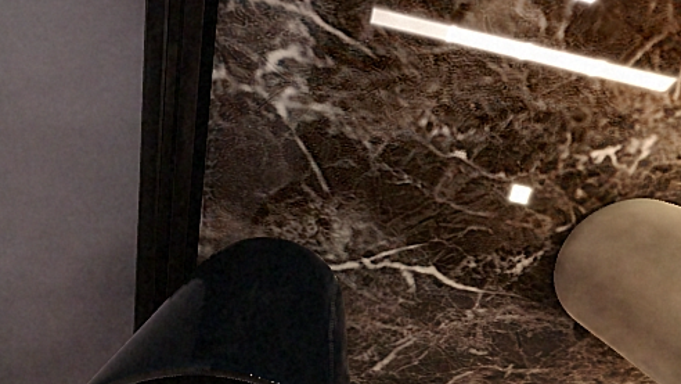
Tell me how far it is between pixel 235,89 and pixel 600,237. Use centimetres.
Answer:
My estimate is 24.3 centimetres.
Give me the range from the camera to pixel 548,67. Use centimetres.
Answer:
Depth: 16.1 centimetres.
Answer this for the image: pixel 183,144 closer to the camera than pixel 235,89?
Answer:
no
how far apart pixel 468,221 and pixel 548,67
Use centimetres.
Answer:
Roughly 10.8 centimetres.
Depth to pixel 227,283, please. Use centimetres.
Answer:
Looks like 10.9 centimetres.
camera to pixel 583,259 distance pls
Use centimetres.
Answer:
Roughly 16.8 centimetres from the viewpoint.
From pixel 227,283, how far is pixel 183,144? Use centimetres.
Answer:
I'd say 15.5 centimetres.
